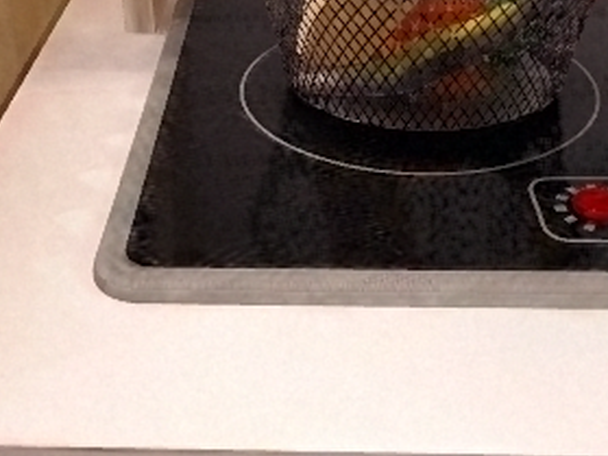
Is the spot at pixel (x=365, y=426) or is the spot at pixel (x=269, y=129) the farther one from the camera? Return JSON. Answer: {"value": "spot at pixel (x=269, y=129)"}
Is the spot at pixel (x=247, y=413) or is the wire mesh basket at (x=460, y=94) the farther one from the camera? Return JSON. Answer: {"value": "wire mesh basket at (x=460, y=94)"}
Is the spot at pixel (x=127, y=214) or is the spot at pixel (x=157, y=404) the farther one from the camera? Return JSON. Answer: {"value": "spot at pixel (x=127, y=214)"}
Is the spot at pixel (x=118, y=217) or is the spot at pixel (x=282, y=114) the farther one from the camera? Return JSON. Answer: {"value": "spot at pixel (x=282, y=114)"}
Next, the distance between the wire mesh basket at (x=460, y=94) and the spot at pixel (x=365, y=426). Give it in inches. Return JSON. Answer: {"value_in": 5.2}
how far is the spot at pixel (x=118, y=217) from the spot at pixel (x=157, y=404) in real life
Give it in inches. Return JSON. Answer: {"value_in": 2.5}
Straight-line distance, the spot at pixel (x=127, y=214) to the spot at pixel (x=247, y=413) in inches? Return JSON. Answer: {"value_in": 2.9}
